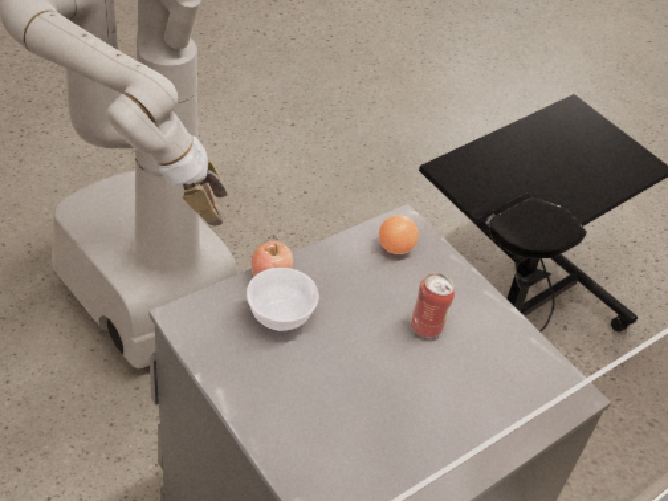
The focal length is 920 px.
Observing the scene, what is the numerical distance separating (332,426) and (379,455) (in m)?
0.094

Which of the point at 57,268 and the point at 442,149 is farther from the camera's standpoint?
the point at 442,149

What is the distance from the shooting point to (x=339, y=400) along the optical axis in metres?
1.573

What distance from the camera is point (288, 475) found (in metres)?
1.461

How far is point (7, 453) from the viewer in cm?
242.8

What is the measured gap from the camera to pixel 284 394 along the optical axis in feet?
5.154

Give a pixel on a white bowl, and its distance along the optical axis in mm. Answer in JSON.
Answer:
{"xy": [271, 289], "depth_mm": 1698}

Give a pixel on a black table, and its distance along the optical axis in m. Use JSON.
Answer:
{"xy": [484, 171], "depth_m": 2.452}

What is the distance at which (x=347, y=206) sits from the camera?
10.670 ft

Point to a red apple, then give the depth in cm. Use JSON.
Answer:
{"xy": [282, 253], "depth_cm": 170.7}

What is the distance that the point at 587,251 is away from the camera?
3.212 meters

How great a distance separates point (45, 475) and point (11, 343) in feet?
1.524

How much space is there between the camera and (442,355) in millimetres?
1666

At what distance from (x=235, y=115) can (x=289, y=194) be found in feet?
1.591

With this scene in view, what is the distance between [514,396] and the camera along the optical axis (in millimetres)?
1616

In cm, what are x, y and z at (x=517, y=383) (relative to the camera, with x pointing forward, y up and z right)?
(163.8, -23.9, 32.9)

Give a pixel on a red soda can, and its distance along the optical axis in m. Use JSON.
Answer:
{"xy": [432, 289], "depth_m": 1.615}

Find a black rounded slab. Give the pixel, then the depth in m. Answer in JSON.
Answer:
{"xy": [540, 231], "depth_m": 2.248}

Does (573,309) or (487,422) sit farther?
(573,309)

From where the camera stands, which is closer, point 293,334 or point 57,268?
point 293,334

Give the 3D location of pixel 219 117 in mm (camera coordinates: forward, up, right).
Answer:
(3538, 512, -441)

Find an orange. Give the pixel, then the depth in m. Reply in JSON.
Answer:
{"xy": [403, 236], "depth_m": 1.786}

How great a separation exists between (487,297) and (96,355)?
135.7 cm
